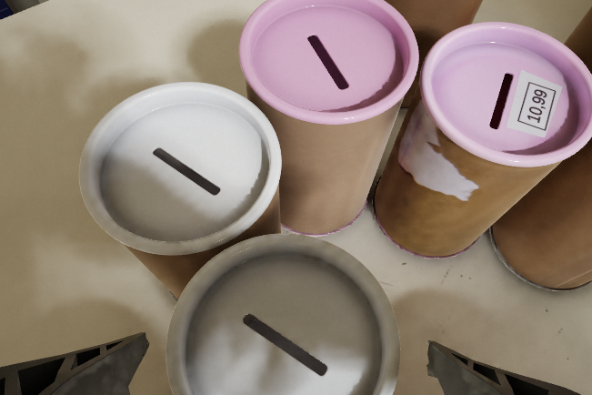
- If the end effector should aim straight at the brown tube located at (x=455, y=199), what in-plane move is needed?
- right 0.075 meters, up 0.040 meters
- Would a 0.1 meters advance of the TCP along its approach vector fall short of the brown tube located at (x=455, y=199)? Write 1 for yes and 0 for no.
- 0
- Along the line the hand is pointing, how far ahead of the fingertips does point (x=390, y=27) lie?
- approx. 0.081 meters
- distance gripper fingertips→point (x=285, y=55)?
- approx. 0.125 meters
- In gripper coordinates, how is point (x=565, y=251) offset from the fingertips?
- right 0.139 meters, up 0.012 meters, forward 0.088 meters
